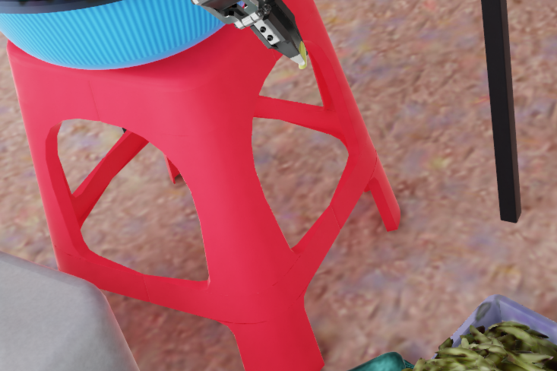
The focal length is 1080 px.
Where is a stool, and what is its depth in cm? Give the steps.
Location: (249, 286)
Edges: (53, 251), (369, 134)
Size in pixels = √((369 − 53)² + (251 − 134)²) = 337 px
Real size ≈ 42.5 cm
Depth = focal length × real size / size in pixels = 1080 × 42.5 / 337 = 136.2 cm
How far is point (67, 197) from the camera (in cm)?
129.8
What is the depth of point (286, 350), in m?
1.315
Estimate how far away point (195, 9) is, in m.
1.071
